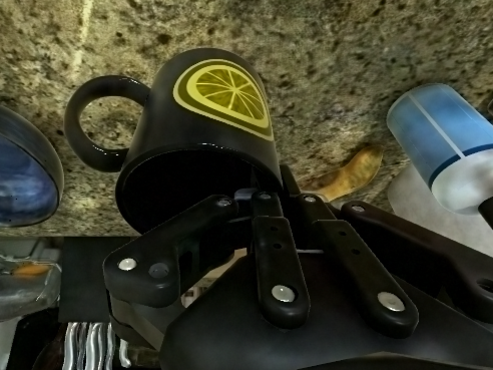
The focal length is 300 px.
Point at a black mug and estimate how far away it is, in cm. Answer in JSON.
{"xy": [201, 112], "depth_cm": 13.5}
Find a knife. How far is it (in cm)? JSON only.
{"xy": [91, 367], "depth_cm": 53.9}
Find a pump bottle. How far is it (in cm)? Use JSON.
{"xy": [451, 150], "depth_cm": 24.8}
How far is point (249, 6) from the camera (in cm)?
25.8
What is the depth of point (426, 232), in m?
0.10
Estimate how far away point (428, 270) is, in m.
0.11
